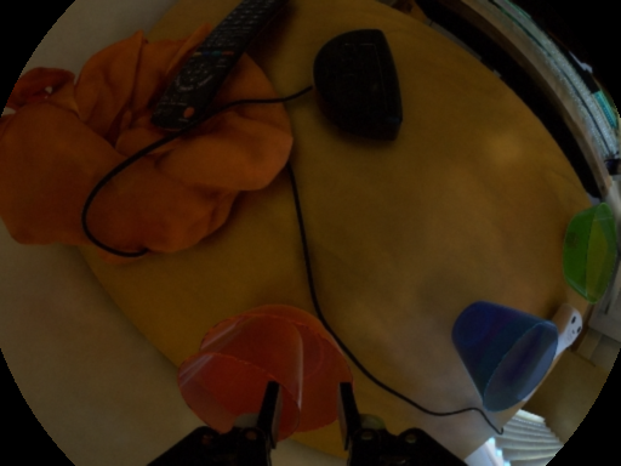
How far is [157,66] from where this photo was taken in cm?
13.1

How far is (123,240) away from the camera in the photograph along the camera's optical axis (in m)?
0.132

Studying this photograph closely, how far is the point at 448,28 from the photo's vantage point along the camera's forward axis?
0.801 ft

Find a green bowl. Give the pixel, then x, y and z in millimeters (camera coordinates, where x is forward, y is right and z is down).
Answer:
(567, 265), at (139, 295, 37)

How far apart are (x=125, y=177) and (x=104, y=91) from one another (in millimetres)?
115

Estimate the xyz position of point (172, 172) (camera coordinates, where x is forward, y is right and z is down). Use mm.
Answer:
(115, -81, -35)

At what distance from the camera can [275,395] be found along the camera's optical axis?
3.82 inches

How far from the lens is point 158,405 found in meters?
0.156

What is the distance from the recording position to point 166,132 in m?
0.150

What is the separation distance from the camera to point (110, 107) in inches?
4.66

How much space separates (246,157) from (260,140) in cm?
2.1

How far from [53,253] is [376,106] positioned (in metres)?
0.453

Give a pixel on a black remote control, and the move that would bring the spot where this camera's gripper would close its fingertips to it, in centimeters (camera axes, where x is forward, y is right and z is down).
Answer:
(238,30), offset (2.7, -6.4, -27.5)

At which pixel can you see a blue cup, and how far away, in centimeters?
(512,339), 9.0 centimeters

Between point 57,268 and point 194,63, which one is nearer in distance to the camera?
point 194,63

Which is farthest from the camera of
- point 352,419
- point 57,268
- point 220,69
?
point 57,268

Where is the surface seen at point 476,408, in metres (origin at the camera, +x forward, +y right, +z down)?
(0.166, 0.202, 0.213)

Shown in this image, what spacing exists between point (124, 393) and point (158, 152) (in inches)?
9.48

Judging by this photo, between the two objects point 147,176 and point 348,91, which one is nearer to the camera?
point 147,176

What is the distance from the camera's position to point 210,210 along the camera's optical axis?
0.156 metres
